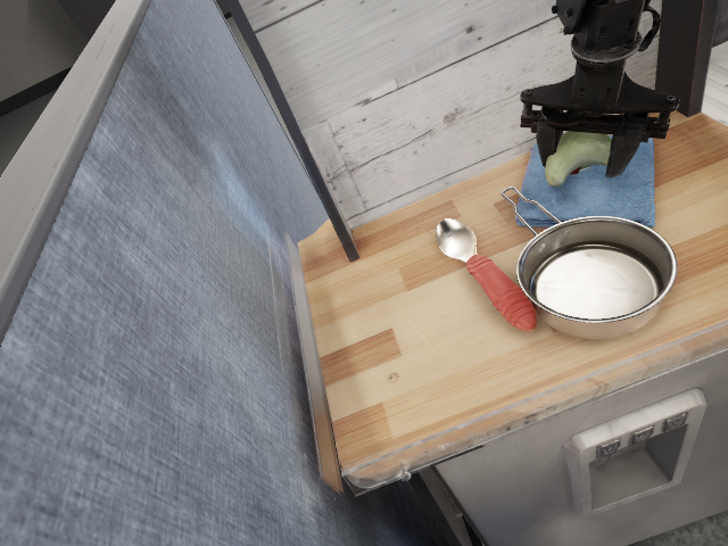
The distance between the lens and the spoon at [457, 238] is 43 cm.
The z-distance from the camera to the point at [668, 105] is 31 cm.
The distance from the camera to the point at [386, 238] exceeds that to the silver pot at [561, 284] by 11 cm.
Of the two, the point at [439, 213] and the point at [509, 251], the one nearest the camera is the point at [509, 251].
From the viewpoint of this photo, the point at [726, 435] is 48 cm away.
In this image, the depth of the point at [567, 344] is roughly 33 cm.
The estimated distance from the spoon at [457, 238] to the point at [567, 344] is 14 cm.
